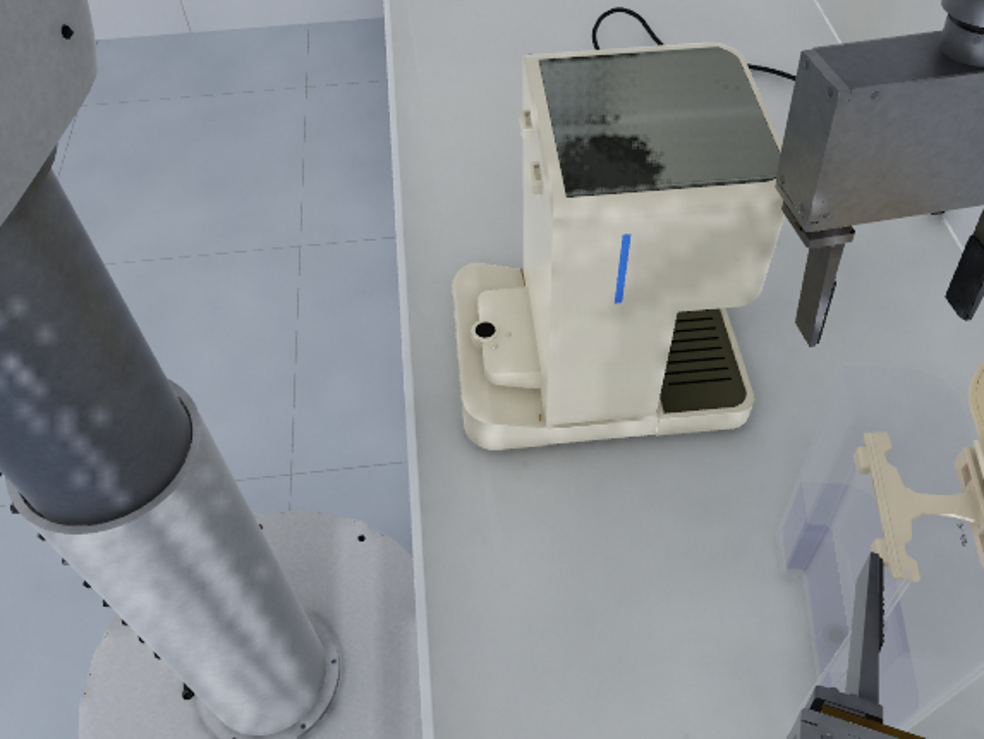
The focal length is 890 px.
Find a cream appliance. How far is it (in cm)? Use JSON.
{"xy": [667, 164], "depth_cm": 61.1}
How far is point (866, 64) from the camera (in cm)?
43.0
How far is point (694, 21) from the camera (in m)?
1.213
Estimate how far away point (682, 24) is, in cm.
120.8
